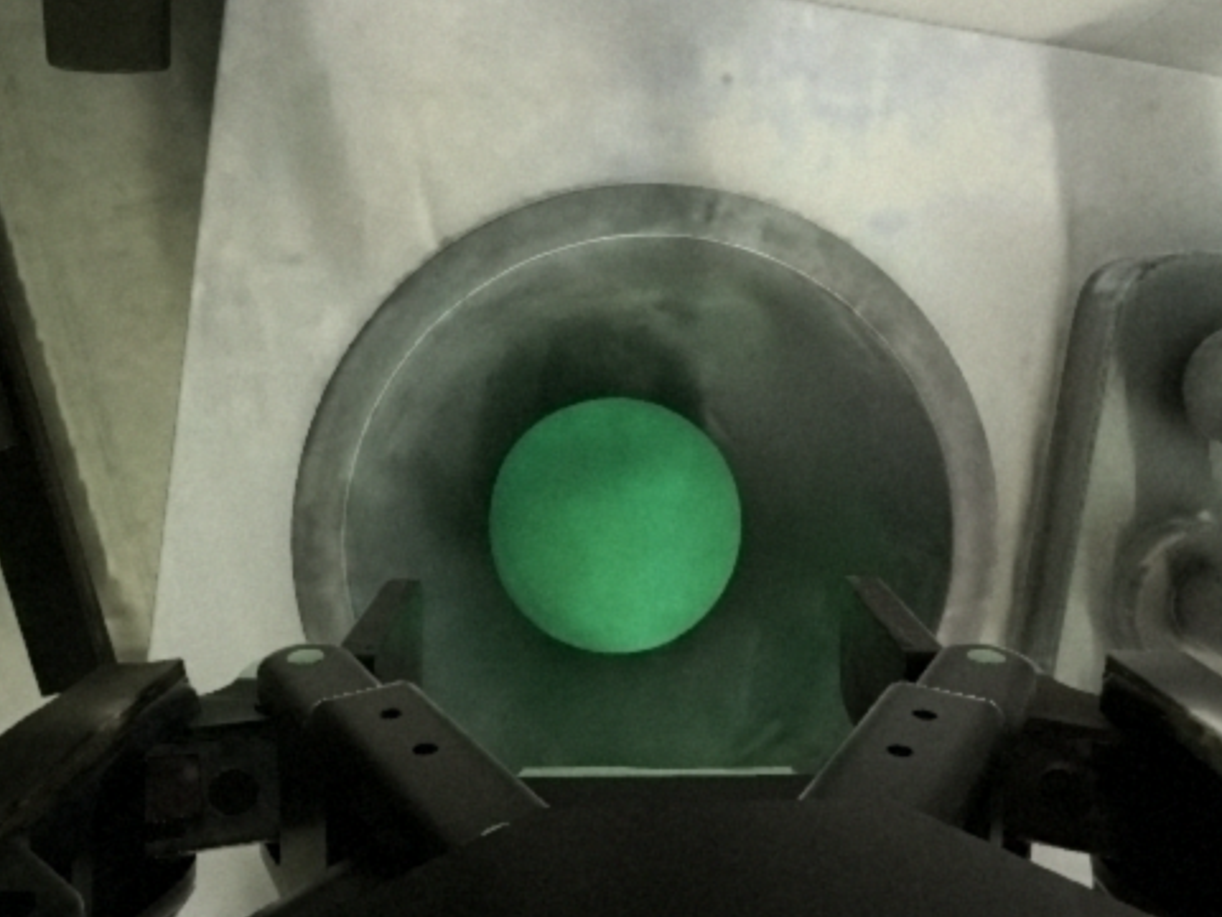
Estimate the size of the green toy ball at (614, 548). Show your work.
Physical size: about 6.2 cm
Endpoints: (614, 397), (614, 651)
Size in the image = 651 - 397 = 254 px
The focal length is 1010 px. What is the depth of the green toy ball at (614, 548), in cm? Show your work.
Distance from the camera = focal length * physical size / size in the image = 1010 * 6.2 / 254 = 24.7 cm
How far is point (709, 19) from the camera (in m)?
0.227
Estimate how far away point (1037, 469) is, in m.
0.244
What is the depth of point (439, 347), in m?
0.243
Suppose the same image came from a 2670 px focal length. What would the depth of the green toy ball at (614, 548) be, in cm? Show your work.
Distance from the camera = focal length * physical size / size in the image = 2670 * 6.2 / 254 = 65.2 cm
